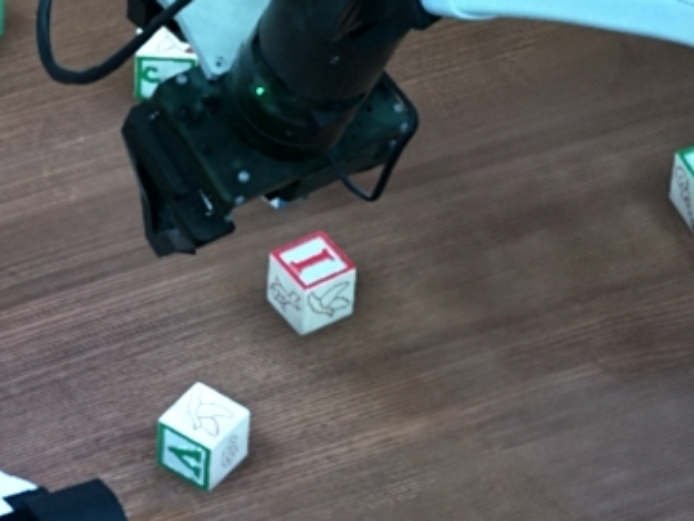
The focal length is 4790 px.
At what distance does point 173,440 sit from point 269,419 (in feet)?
0.197

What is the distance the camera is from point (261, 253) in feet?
7.473

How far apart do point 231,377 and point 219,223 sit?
14.4cm

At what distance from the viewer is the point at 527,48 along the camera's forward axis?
2.392 m

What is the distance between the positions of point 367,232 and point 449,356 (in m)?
0.089

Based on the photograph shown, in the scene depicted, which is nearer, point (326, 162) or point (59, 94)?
point (326, 162)

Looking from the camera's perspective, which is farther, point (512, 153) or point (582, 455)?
point (512, 153)

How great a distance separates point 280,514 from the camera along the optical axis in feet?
7.087

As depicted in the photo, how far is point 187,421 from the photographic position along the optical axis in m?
2.156

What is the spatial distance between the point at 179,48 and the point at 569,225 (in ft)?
0.686

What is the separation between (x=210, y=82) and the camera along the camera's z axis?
209.1 centimetres

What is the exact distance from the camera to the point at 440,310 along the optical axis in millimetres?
2258

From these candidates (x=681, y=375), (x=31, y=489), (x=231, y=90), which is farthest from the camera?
(x=681, y=375)

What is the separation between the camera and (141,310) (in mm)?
2246

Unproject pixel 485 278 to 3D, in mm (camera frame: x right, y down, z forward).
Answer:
(66, 9, 2275)

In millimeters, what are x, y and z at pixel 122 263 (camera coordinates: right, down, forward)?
(-106, 1, 2268)

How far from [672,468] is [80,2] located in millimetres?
413

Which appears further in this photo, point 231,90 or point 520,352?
point 520,352

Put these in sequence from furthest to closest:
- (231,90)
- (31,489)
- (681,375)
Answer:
(681,375) > (231,90) > (31,489)

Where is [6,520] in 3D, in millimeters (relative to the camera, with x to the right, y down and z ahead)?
(-108, 82, 1515)

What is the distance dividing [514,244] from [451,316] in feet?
0.194

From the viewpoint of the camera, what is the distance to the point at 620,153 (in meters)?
2.342

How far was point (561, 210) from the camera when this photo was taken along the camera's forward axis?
231.1cm
